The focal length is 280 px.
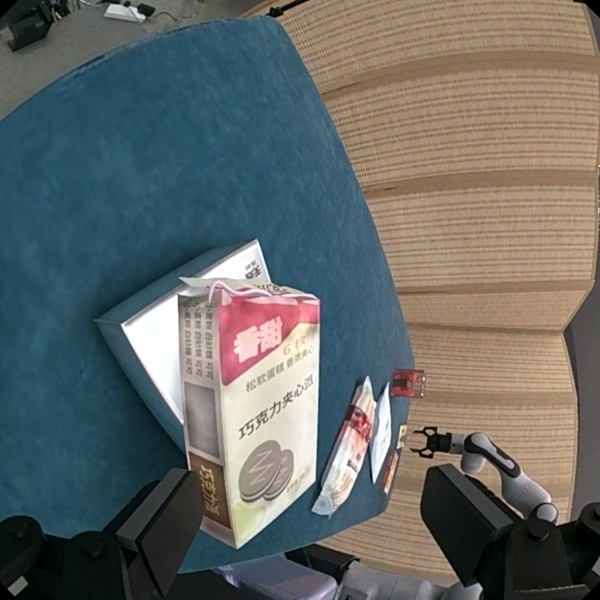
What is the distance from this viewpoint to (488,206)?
3.284 ft

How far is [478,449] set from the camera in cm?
74.5

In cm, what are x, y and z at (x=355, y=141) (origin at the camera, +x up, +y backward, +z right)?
(66.6, -105.1, 23.2)

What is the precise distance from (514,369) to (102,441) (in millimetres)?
1783

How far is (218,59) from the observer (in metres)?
0.22

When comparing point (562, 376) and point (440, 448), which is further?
point (562, 376)

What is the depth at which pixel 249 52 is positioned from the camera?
0.857ft

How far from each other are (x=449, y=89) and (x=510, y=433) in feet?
5.22

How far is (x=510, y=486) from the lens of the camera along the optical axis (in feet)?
1.96

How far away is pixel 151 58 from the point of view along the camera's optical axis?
154 millimetres

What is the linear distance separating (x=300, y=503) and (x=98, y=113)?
495mm

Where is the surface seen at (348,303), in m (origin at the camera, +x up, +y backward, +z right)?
(-0.006, -0.498, 0.087)

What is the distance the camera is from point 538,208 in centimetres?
88.0

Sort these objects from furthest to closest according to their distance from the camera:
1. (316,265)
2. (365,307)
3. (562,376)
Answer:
(562,376), (365,307), (316,265)

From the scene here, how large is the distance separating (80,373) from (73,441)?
4.4cm

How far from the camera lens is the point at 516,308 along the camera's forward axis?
1.22 m

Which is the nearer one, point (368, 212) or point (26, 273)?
point (26, 273)
